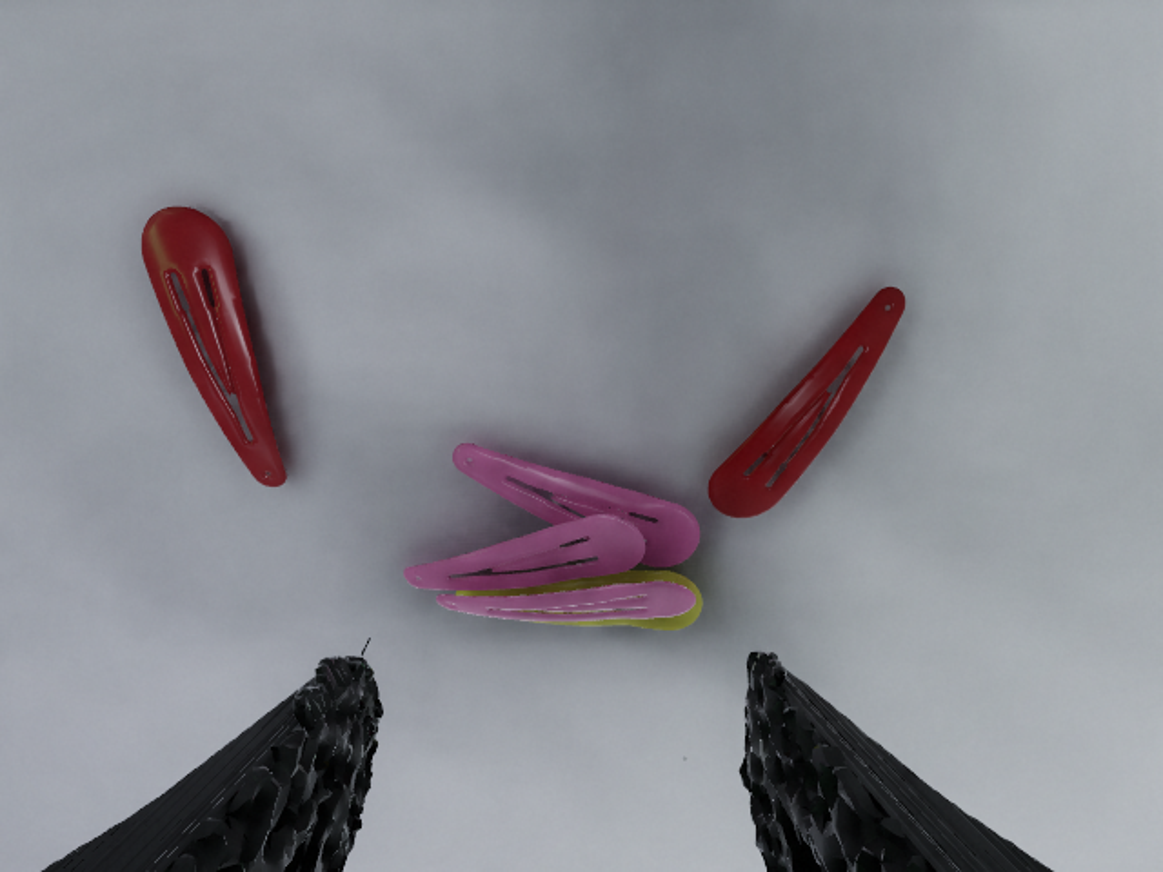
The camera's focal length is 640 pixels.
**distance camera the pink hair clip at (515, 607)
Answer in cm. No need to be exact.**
Around 11 cm.

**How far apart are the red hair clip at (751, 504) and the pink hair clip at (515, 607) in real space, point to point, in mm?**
Around 44 mm.

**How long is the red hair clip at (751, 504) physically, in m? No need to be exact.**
Around 0.04 m.

